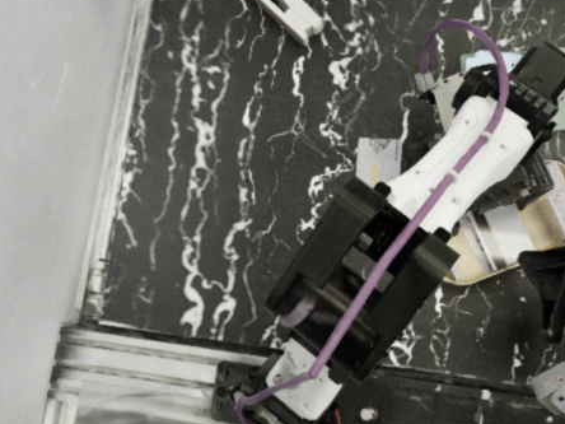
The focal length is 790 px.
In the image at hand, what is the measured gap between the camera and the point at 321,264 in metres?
0.547

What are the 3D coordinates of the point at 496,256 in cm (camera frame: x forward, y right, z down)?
(92.8, 25.1, 5.2)

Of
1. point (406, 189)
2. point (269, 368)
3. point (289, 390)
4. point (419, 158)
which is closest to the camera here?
point (406, 189)

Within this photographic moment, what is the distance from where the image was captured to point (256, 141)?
100.9 centimetres

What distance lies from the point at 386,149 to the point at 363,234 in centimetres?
46.4

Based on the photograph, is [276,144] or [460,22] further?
[276,144]

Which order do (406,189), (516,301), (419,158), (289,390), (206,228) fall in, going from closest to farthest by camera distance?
(406,189) → (289,390) → (419,158) → (516,301) → (206,228)

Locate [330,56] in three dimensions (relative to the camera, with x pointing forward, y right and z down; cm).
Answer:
(101.9, 6.1, -19.9)

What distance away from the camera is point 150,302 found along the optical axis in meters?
0.986

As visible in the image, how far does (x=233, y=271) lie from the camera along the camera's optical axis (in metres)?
0.982

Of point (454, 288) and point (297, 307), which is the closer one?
point (297, 307)

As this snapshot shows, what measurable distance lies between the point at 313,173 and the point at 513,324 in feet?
0.985

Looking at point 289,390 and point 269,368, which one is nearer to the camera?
point 289,390

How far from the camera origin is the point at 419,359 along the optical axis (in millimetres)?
936

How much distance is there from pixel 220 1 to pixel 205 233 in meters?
0.309

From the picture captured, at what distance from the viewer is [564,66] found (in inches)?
28.98

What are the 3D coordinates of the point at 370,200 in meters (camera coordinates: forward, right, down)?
(0.535, 0.060, -0.008)

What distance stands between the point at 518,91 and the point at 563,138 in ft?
1.052

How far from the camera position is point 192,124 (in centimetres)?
102.4

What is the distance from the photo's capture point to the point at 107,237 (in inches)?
40.22

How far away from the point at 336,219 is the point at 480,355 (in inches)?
18.41

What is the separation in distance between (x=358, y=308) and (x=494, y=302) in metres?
0.470

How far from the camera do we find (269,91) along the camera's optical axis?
1.020 m
